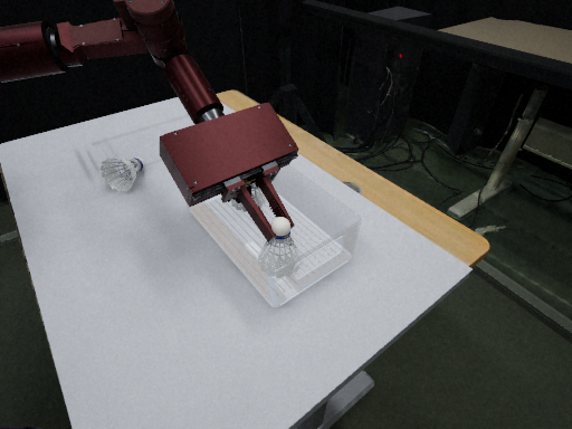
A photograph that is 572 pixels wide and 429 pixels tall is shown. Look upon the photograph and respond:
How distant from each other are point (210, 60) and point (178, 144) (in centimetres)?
156.3

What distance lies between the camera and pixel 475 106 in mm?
1793

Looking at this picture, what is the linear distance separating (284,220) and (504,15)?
6.175ft

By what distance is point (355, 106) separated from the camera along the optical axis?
197.6 cm

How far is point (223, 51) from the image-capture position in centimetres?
176.6

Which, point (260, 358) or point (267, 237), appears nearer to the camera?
point (260, 358)

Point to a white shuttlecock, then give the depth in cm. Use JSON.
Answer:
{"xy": [277, 223], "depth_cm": 42.3}

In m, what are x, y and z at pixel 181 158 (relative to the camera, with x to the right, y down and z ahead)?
(-0.124, -0.067, 0.410)

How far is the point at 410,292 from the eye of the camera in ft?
1.51

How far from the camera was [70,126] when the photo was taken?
0.80 metres

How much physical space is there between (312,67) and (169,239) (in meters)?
1.77

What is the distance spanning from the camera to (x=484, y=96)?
177.9cm

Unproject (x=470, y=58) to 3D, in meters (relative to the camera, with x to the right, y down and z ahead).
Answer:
(0.582, -0.490, 1.086)

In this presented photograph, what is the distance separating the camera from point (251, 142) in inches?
17.77

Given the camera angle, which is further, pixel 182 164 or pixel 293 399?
pixel 182 164

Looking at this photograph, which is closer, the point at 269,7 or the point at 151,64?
the point at 151,64

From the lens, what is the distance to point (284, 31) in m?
1.76

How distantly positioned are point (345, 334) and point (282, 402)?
0.11 metres
